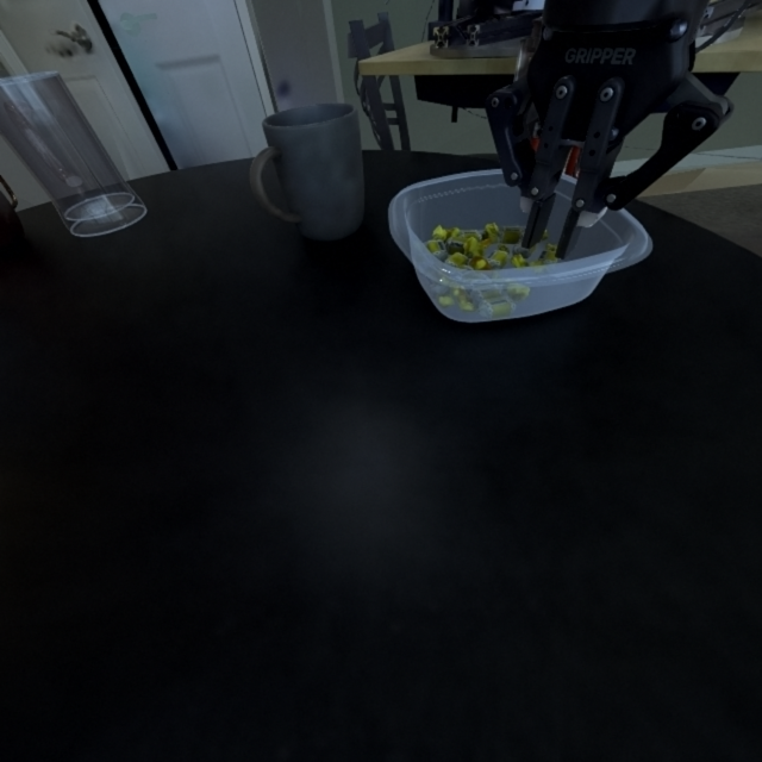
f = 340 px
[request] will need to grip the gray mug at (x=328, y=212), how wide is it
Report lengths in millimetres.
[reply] 107 mm
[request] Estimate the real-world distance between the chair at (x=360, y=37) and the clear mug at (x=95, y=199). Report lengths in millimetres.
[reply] 836 mm
